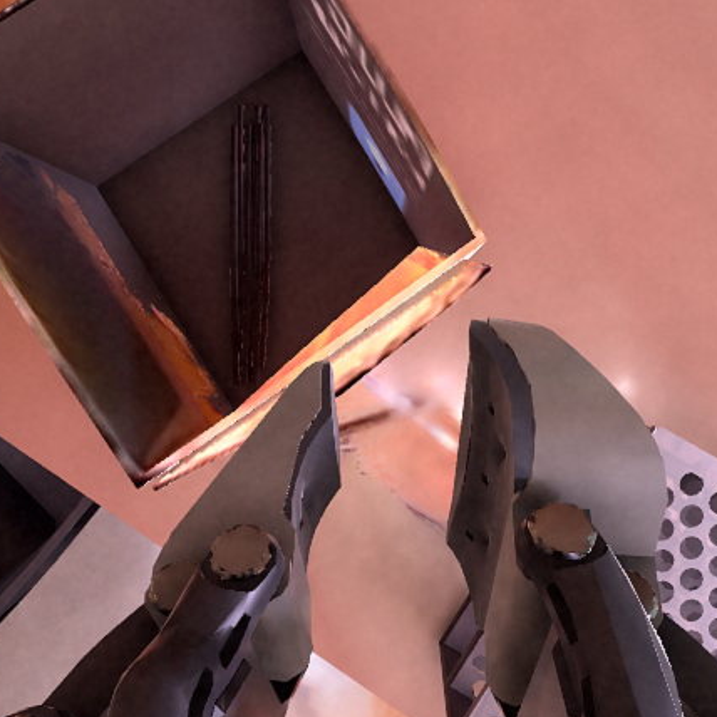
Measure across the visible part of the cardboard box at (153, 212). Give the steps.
Real size ≈ 13.0 cm
Opposite edges: (13, 302), (388, 64)
Size in the image = √((388 - 13)² + (302 - 64)²) = 444 px
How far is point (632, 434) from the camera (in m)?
0.080
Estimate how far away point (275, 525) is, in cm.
9.3
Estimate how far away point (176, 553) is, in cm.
9.1
